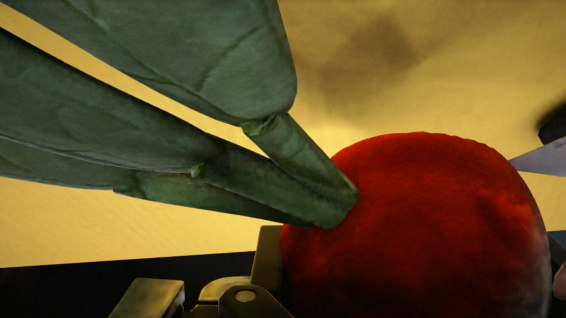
Input: The spot at pixel (369, 130) — depth?
A: 0.287 m
B: 0.146 m
Output: A
Input: Next: the spot at pixel (189, 169) or the spot at pixel (68, 240), which is closer to the camera?
A: the spot at pixel (189, 169)
B: the spot at pixel (68, 240)
Output: A
Input: Compute the depth of the spot at pixel (181, 1) in camera coordinates.
A: 0.074 m
B: 0.037 m
C: 0.009 m
D: 0.019 m
Output: A
